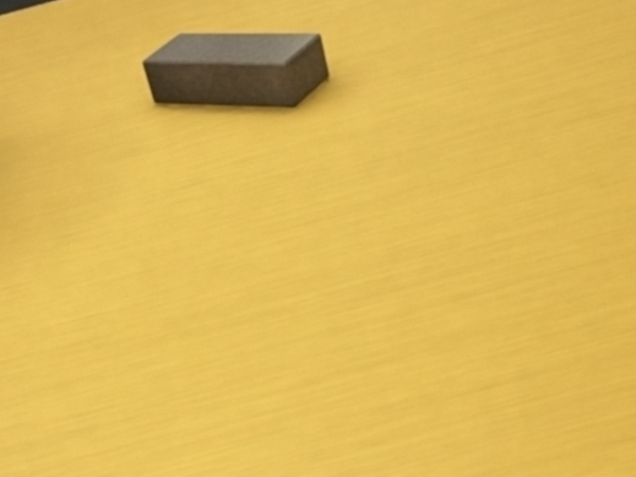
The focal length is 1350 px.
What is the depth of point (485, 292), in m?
0.653
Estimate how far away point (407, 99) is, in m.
0.860
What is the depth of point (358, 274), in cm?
69.6
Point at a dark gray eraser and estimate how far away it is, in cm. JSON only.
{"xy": [232, 69], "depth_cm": 89.7}
